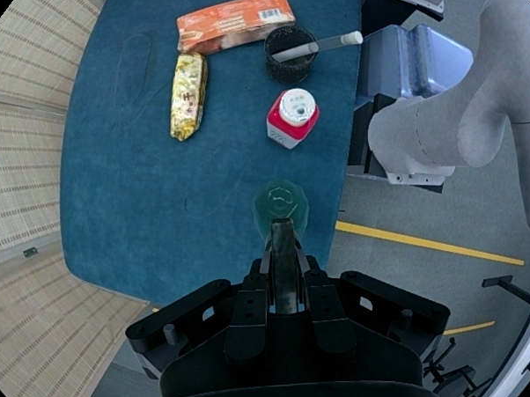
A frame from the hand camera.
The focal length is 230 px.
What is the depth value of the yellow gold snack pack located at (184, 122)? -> 0.381 metres
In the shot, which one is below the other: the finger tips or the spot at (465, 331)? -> the spot at (465, 331)
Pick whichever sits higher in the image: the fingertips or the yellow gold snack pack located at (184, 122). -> the yellow gold snack pack located at (184, 122)
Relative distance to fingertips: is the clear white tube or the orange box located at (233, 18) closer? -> the clear white tube
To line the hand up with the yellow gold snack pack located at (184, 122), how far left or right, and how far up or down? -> left 0.175 metres / up 0.153 metres
